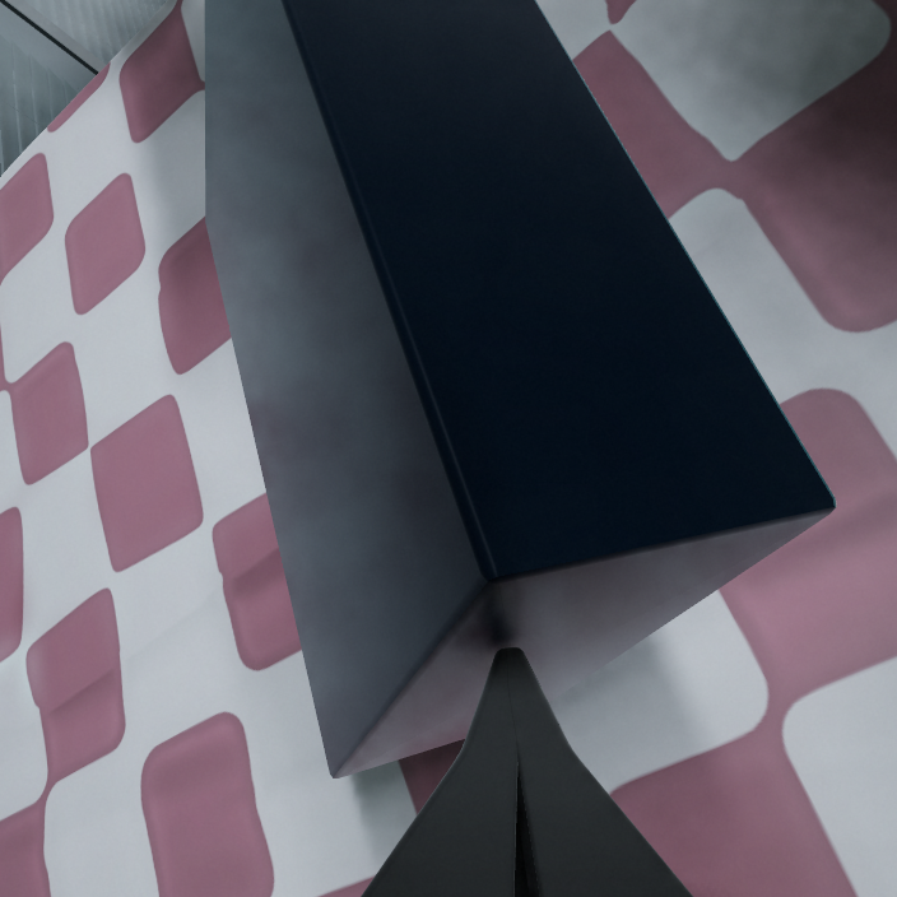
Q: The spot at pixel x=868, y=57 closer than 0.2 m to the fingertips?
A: no
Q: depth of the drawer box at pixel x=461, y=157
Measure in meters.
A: roughly 0.137 m
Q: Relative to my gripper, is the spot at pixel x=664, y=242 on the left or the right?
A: right
